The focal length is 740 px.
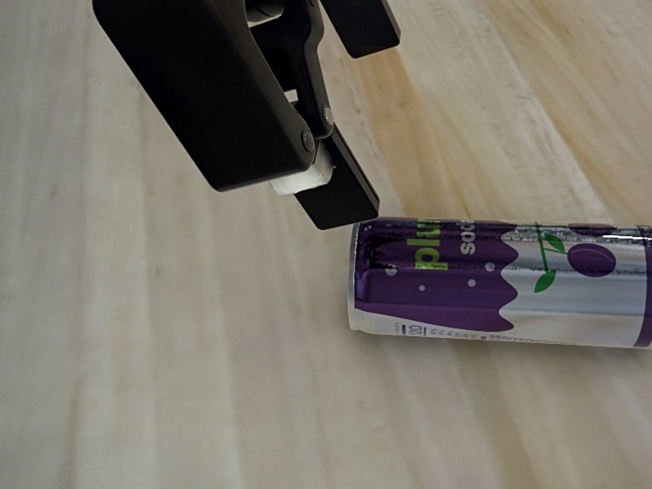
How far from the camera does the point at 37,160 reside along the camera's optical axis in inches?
17.61

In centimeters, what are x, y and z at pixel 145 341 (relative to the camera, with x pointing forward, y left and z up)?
(35.5, 8.6, -4.6)

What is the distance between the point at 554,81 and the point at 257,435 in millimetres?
282

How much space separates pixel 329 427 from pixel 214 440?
0.05 meters

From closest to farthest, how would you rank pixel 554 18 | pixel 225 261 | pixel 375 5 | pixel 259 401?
pixel 375 5 < pixel 259 401 < pixel 225 261 < pixel 554 18

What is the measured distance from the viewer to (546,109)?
1.433ft

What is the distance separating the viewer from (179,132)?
18.1 centimetres

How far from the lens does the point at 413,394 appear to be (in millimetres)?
325

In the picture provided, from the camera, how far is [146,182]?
0.43m

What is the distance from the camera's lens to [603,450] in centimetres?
30.1

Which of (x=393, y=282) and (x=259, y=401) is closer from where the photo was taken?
(x=393, y=282)

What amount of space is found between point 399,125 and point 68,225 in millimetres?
197

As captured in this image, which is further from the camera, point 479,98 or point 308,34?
point 479,98

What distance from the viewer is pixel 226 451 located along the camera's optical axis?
1.034ft

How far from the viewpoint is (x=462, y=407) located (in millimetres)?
318

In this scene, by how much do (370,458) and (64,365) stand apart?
5.96 inches

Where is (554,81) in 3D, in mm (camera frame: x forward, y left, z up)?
(452, -139, 99)

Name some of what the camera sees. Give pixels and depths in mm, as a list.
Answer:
- soda can (517, 295): 300 mm
